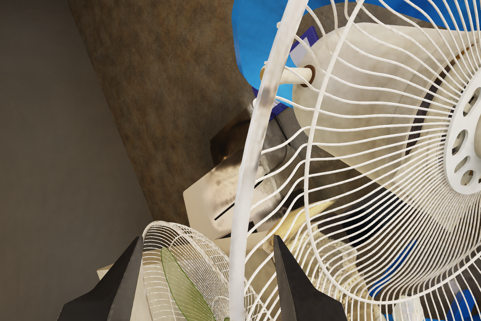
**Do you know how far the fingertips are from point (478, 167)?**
It's 8.2 inches.

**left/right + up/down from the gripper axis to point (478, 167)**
The gripper should go 6.6 inches right and 1.6 inches down.

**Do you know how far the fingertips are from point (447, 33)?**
It's 7.9 inches.

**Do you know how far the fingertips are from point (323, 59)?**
It's 7.7 inches.

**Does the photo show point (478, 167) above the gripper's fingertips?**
Yes.

